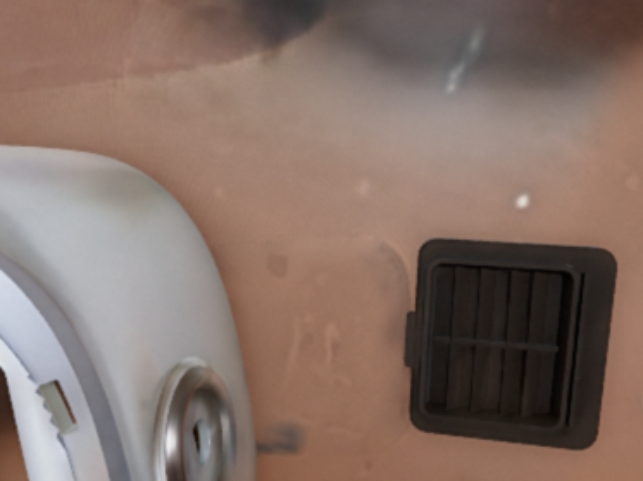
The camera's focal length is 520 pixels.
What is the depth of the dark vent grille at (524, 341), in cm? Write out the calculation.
Actual size ≈ 7.6 cm
Endpoints: (405, 327), (608, 351)
Size in pixels = √((608 - 405)² + (351 - 327)²) = 204 px
Distance = focal length × actual size / size in pixels = 520 × 7.6 / 204 = 19.4 cm
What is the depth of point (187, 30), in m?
0.206
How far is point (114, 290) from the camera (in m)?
0.146
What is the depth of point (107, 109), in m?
0.213
